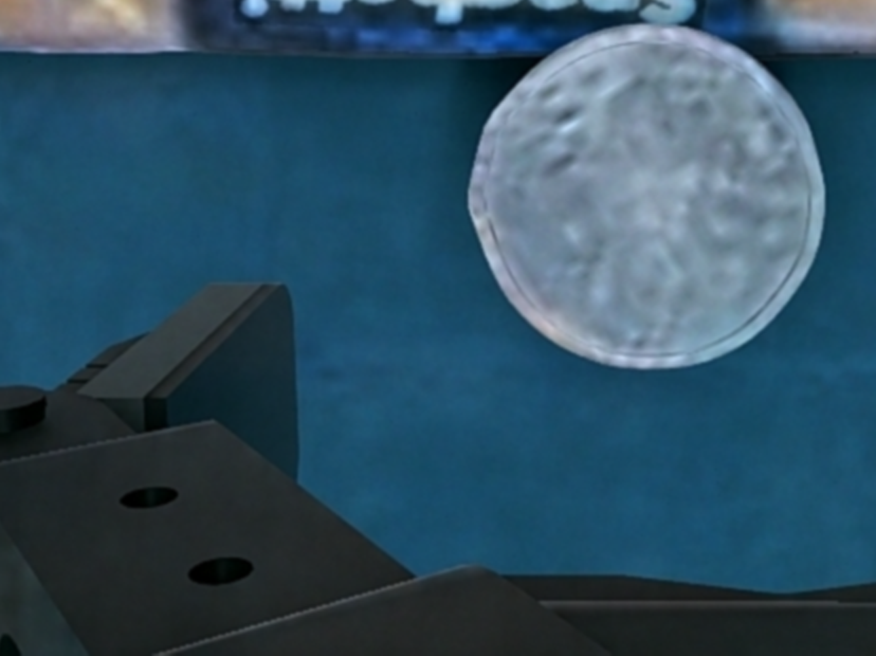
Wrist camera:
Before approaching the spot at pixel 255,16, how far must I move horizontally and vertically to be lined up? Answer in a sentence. Aligning the claw with the spot at pixel 255,16 in the gripper's own frame takes 0.069 m to the left and 0.031 m up.
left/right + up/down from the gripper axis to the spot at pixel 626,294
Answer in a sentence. The in-plane displacement from the gripper axis to the spot at pixel 626,294 amounts to 0.005 m to the left and 0.017 m down.
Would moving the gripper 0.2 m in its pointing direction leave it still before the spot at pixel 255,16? No.
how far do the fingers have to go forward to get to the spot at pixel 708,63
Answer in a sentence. In the pointing direction, the distance still to close between the jaws and the spot at pixel 708,63 is 0.102 m.
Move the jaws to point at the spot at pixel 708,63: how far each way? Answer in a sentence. You point straight at the spot at pixel 708,63 after moving 0.009 m to the right and 0.023 m up.
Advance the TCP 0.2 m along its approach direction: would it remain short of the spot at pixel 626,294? No.
